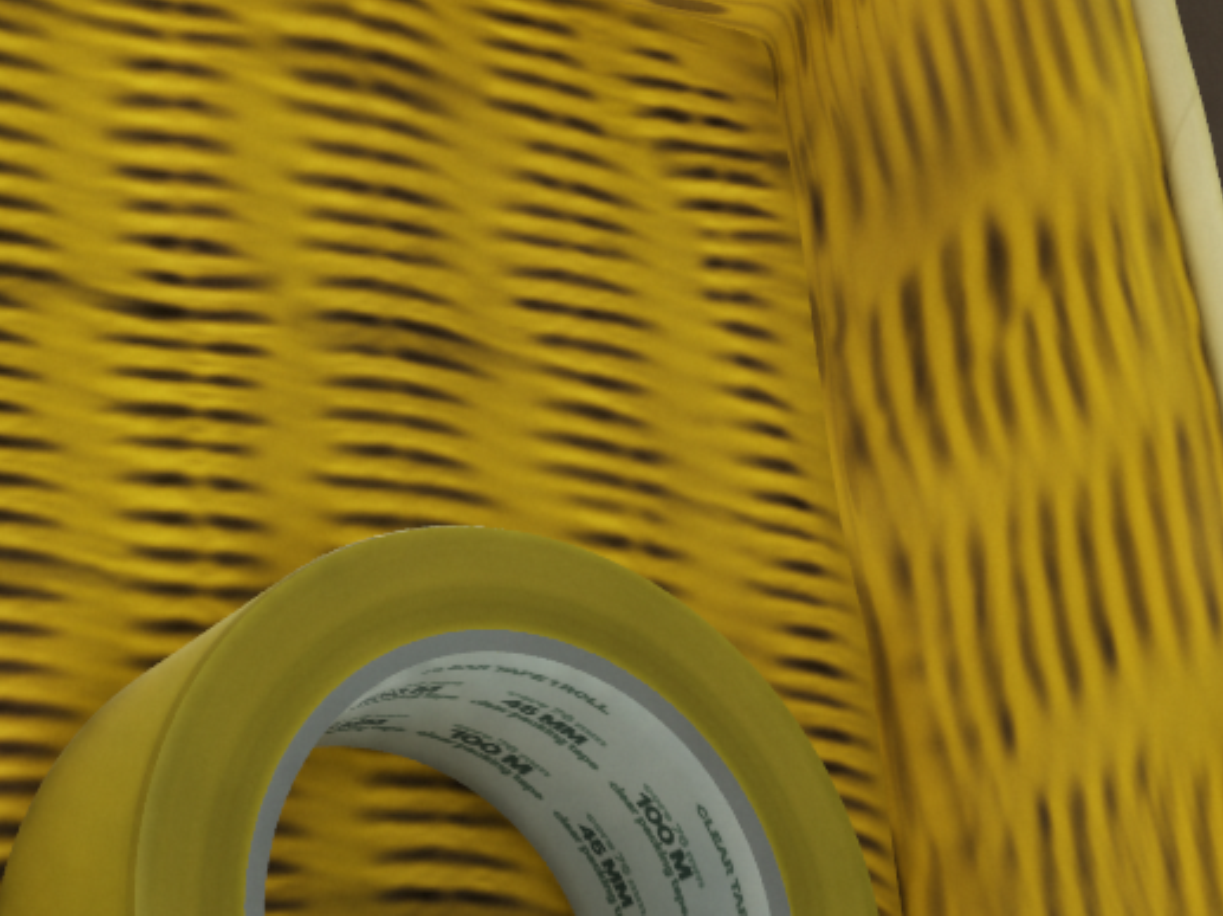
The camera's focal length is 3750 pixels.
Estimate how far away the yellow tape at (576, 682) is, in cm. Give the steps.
Actual span ≈ 9.7 cm
Edge pixels: (87, 720), (796, 720)
Span in the image = 796 − 87 = 709 px
Depth = focal length × actual span ÷ span in the image = 3750 × 9.7 ÷ 709 = 51.3 cm
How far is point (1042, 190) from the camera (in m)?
0.589
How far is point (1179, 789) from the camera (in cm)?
56.2
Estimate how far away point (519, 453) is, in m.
0.568
